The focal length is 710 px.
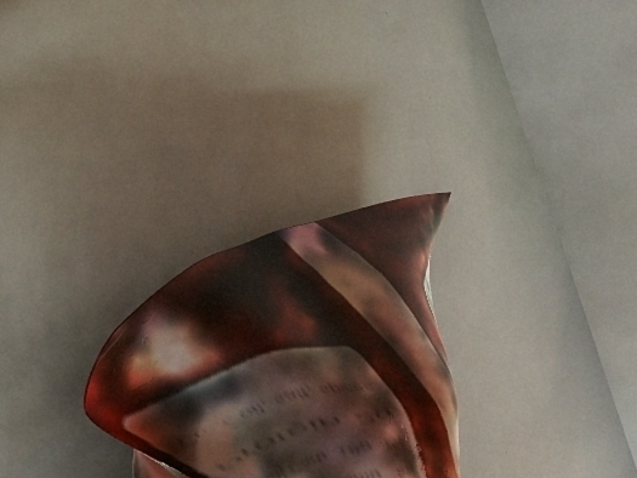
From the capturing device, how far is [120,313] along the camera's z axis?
0.530 feet

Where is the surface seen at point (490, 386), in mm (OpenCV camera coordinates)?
(62, 54, 267)

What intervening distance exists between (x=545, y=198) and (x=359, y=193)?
0.10 meters

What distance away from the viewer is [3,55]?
14.4cm

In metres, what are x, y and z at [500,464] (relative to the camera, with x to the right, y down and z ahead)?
(0.067, 0.085, 0.271)

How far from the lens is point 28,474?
0.14 meters

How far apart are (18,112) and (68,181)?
0.02 metres

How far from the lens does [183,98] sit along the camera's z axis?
17.5cm

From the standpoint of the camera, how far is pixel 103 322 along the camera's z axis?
6.23 inches

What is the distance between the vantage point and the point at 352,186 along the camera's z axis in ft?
0.71

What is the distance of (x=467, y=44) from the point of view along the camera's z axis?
0.26 meters

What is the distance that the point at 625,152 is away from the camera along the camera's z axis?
264 mm

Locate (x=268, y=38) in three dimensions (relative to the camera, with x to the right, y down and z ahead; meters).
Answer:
(-0.014, -0.053, 0.195)

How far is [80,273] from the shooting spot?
0.507 ft

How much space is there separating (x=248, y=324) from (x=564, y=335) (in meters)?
0.22
